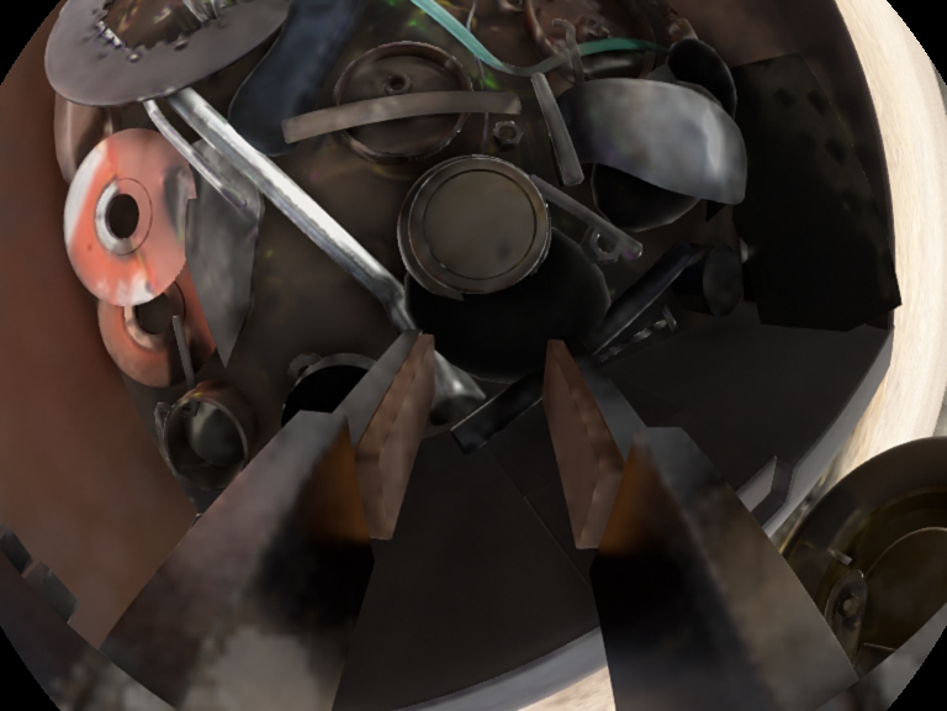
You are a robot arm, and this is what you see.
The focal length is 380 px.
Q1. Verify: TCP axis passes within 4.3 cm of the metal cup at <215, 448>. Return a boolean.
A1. false

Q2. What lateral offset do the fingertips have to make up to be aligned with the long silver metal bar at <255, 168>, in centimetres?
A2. To line the gripper up with the long silver metal bar at <255, 168>, it needs to move 6.6 cm left.

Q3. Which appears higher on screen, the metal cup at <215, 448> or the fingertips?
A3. The fingertips are higher in the image.

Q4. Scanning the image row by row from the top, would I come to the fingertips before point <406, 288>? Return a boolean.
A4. False.

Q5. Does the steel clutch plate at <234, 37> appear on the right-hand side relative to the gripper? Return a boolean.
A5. false

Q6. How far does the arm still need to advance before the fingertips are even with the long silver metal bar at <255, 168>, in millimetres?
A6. The forward distance from the fingertips along the approach axis to the long silver metal bar at <255, 168> is 15 mm.

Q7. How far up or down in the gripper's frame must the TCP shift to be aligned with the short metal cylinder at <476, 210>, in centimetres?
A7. For the arm to point straight at the short metal cylinder at <476, 210>, its up/down shift in gripper coordinates is 3.5 cm up.

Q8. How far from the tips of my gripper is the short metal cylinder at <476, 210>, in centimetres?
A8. From the fingertips, the distance to the short metal cylinder at <476, 210> comes to 4.1 cm.

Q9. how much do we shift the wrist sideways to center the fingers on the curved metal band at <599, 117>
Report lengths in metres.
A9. The lateral shift required before the jaws line up with the curved metal band at <599, 117> is 0.031 m right.

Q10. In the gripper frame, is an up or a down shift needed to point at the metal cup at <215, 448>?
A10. In the gripper's own frame, pointing straight at the metal cup at <215, 448> requires the gripper to move down.

